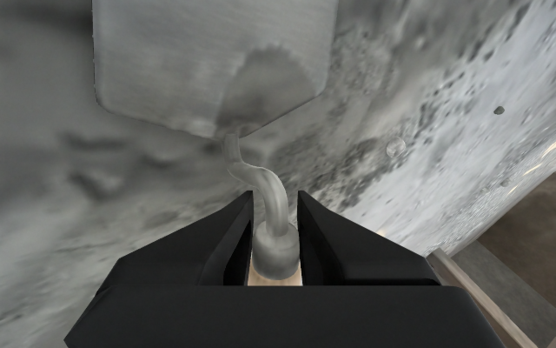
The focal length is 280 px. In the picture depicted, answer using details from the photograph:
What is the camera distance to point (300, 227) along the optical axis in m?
0.12

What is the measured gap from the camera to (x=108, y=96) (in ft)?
0.36

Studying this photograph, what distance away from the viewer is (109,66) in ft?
0.34

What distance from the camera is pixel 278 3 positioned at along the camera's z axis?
119mm

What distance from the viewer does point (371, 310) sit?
0.159ft

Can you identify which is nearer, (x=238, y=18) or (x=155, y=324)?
(x=155, y=324)

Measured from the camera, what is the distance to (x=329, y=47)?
145 millimetres

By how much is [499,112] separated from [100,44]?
457 millimetres

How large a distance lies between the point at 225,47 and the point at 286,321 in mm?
110

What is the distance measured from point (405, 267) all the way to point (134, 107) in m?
0.12

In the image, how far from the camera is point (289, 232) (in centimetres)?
12.1

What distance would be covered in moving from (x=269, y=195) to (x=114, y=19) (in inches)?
3.26

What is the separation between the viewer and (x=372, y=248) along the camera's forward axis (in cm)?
6.3

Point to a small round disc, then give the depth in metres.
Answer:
[394, 150], 0.283 metres

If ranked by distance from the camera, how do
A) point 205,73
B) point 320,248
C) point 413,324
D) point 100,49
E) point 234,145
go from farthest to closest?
point 234,145, point 205,73, point 100,49, point 320,248, point 413,324

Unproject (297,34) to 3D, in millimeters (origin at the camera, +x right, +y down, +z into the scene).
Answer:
(9, -66, 132)

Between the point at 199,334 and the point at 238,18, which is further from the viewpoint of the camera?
the point at 238,18

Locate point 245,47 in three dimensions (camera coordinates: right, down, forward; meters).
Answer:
(-0.014, -0.056, 0.124)
